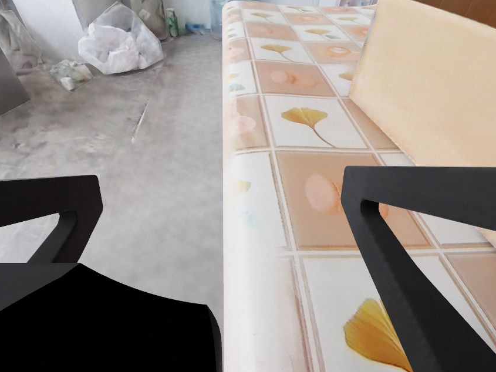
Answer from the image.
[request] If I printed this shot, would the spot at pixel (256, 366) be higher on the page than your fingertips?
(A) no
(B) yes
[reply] (A) no
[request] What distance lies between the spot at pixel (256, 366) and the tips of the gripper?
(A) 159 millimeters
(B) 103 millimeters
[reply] (B) 103 millimeters
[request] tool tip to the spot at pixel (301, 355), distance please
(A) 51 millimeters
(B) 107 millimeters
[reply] (B) 107 millimeters
